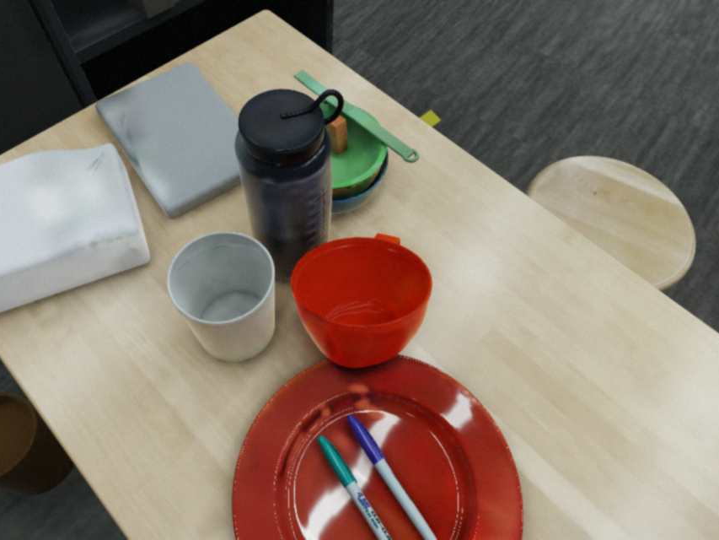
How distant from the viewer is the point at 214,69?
30.78 inches

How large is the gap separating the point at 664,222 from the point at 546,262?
59.2cm

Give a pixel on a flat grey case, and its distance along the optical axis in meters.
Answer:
[170, 144], 0.675 meters

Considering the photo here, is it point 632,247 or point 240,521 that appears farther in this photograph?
point 632,247

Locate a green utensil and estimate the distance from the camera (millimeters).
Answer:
[368,125], 652 millimeters

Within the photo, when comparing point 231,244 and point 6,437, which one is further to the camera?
point 6,437

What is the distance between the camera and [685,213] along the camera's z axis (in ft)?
3.65

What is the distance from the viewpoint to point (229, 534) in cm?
48.3

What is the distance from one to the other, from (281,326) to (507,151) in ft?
5.59

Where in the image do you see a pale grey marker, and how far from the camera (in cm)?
[360, 501], 49.1 cm

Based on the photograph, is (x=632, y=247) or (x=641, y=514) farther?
(x=632, y=247)

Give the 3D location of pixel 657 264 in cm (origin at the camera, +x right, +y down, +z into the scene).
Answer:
(56.8, -1.0, 104.4)

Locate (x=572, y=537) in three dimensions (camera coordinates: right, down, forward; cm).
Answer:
(19.8, 24.8, 50.6)

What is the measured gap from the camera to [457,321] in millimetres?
606

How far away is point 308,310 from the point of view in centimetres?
48.4

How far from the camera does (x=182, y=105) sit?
709 millimetres

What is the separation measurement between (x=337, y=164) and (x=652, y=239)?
2.357 ft

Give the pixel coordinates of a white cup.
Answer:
(220, 289)

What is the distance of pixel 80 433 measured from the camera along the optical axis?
516mm

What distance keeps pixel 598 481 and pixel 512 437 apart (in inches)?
3.50

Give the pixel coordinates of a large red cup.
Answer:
[362,293]

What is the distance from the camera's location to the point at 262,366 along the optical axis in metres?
0.56
